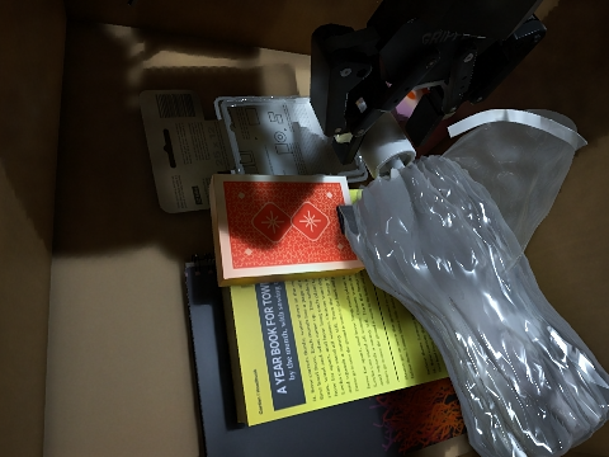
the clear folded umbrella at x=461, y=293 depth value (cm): 22.7
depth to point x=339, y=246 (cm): 25.0
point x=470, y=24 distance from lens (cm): 17.5
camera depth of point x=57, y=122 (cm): 27.2
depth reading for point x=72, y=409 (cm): 22.0
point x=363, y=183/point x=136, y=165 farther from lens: point x=363, y=183
